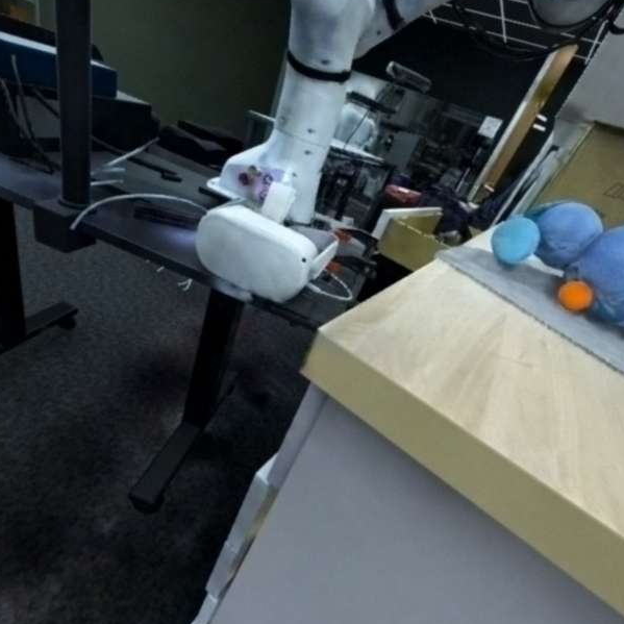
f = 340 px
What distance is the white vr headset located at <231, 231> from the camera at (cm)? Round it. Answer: 42
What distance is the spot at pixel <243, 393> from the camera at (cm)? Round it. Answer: 131
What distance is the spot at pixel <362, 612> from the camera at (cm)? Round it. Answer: 29
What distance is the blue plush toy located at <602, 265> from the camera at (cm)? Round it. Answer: 45
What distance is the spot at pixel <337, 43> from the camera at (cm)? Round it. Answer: 50
